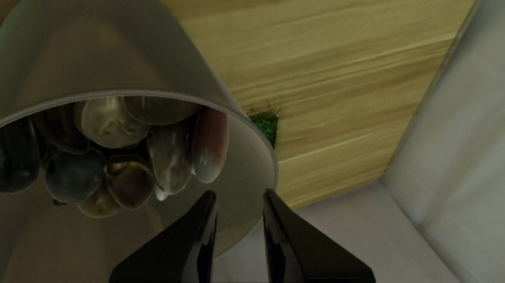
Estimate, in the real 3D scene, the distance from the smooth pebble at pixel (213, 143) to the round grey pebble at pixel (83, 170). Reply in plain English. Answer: The distance is about 0.083 m.
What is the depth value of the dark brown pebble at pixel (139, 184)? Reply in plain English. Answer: Close to 0.197 m.
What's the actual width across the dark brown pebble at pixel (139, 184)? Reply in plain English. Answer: 0.033 m or so.
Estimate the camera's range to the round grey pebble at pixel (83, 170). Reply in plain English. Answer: Maybe 0.179 m.
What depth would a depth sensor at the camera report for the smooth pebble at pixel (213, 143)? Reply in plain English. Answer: Maybe 0.187 m.
